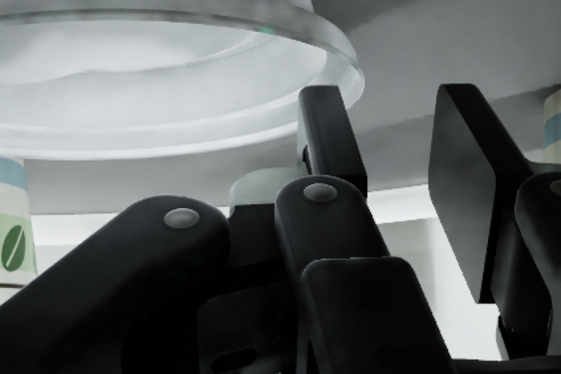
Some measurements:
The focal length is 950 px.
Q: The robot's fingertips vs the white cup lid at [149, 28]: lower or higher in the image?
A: Lower
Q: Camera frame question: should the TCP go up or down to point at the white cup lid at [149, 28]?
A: up
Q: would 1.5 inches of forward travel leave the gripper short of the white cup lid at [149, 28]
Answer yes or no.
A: No
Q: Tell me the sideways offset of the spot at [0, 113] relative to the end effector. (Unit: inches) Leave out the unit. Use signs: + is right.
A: -2.9
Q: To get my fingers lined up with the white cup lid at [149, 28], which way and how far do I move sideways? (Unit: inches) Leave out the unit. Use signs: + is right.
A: -1.6
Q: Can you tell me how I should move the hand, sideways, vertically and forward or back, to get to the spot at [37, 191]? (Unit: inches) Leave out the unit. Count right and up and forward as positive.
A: -3.7, -4.0, 6.6
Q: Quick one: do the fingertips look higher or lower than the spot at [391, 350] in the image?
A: Higher
